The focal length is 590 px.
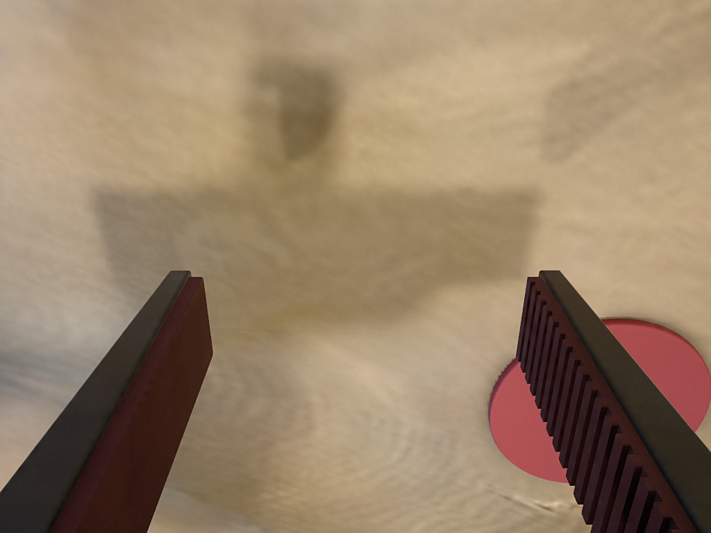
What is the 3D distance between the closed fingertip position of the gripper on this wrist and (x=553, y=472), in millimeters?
168

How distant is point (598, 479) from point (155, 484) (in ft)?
0.24

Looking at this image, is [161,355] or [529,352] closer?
[161,355]

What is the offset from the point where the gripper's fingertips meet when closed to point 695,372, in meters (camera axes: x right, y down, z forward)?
(0.131, 0.033, 0.089)

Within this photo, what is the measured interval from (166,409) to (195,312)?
0.02 m

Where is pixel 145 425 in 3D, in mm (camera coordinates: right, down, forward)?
(-34, 25, 94)

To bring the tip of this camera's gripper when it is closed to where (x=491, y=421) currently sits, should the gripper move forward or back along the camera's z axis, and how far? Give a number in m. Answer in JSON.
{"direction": "forward", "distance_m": 0.104}

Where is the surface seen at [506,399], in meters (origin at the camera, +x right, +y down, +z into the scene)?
(0.061, 0.054, 0.238)

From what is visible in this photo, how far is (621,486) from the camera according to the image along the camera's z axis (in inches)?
3.29

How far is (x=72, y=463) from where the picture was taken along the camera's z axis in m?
0.08

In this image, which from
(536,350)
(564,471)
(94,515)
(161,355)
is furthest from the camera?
(564,471)

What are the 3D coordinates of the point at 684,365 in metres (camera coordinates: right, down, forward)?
(0.128, 0.038, 0.228)

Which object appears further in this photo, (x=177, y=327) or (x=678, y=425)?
(x=177, y=327)

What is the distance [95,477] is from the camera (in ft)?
0.26

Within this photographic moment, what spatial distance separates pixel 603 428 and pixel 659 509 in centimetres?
1.7

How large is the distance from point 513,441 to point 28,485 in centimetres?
21.1

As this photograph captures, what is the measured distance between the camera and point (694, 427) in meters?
0.24

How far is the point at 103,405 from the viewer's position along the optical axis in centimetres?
8.9

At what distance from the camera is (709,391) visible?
0.769 feet

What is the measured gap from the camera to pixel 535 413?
0.794ft

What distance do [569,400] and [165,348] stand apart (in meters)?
0.07

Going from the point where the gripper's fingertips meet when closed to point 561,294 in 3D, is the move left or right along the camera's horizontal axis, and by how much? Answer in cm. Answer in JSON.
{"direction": "right", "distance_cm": 4.0}

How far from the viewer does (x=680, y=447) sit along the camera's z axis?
8.1 cm

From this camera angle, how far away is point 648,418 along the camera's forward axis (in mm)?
87

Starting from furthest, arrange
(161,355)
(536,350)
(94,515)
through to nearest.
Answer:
(536,350) > (161,355) > (94,515)

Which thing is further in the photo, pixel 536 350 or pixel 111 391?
pixel 536 350
